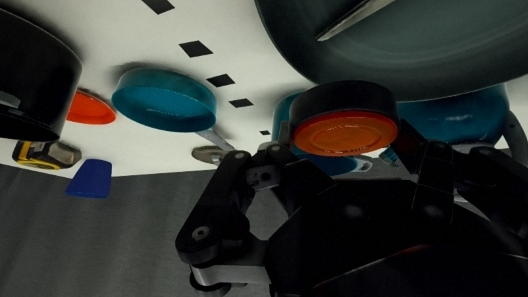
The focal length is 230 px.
<question>hey which is further back, the blue cup or the shallow teal pan
a) the shallow teal pan
b) the blue cup</question>
<answer>b)</answer>
<question>What's the z-distance of the orange topped disc at <357, 105> from the camera?
a) 23.2 cm
b) 3.6 cm
c) 6.7 cm
d) 12.5 cm</question>
<answer>d)</answer>
<question>Teleop here, how wide is the orange topped disc at <357, 105> so I can set the jaws?
a) 6.4 cm
b) 3.2 cm</question>
<answer>a)</answer>
<question>Could you work out the distance between the shallow teal pan at <131, 97> and the blue cup at <84, 181>?
a) 35.6 cm
b) 13.6 cm
c) 22.0 cm
d) 8.4 cm</question>
<answer>a)</answer>
